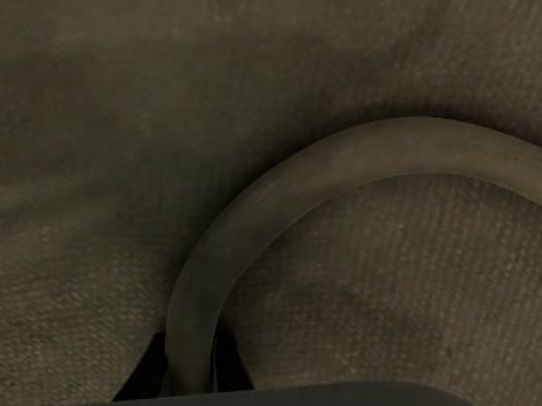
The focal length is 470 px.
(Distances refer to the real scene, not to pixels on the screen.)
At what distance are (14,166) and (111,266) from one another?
1.57 inches

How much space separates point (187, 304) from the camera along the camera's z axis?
0.12m

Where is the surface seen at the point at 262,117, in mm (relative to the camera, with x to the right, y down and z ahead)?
(-2, -22, 119)

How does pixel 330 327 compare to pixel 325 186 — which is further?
pixel 330 327

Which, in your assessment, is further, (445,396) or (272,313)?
(272,313)

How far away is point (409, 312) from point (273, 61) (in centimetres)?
8.8

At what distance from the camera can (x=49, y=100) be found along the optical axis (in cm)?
10.5

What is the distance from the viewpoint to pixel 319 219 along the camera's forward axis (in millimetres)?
138

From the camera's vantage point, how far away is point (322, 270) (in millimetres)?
146

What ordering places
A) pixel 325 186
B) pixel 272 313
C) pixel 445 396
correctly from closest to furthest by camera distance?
pixel 445 396 → pixel 325 186 → pixel 272 313

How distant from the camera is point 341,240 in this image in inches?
5.59

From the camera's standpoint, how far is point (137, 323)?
145 mm

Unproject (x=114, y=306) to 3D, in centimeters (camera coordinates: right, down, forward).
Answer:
(-4.8, 3.2, 14.1)

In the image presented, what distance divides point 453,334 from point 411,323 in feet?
0.04

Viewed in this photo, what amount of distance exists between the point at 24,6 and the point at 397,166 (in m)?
0.09

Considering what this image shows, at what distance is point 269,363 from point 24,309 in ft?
0.26

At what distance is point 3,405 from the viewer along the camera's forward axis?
150 mm

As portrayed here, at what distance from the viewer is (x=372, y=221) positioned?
0.460 ft

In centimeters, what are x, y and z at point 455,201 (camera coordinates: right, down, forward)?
(5.1, -0.1, 13.9)

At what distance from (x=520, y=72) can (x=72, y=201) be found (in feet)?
0.40

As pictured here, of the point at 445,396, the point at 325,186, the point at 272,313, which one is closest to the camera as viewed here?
the point at 445,396

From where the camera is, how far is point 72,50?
0.10m
